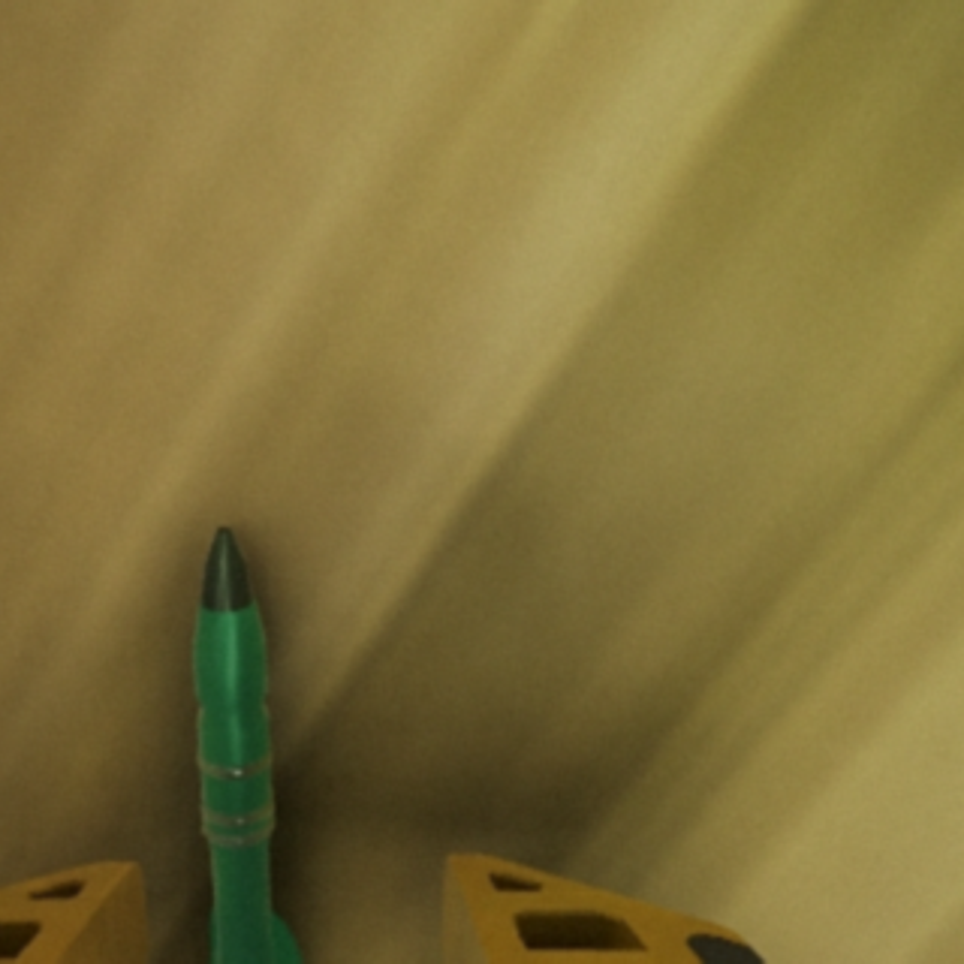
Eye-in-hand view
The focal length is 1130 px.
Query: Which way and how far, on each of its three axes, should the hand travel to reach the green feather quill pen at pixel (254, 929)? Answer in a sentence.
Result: 0.6 centimetres to the left, 0.8 centimetres down and 0.6 centimetres forward to get there.
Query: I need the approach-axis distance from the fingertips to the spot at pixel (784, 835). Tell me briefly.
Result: Close to 1.5 centimetres.
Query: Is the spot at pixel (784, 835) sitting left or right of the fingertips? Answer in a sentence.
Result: That's right.
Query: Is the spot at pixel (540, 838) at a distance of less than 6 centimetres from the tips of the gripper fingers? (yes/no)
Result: Yes.
